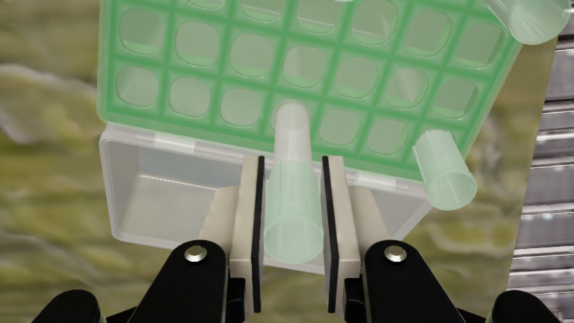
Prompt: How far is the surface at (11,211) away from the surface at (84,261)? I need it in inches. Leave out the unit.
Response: 2.4

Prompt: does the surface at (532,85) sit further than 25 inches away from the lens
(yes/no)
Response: No.

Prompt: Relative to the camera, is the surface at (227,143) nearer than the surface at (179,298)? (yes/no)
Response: No.

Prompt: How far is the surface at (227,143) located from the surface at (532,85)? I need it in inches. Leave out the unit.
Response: 8.4

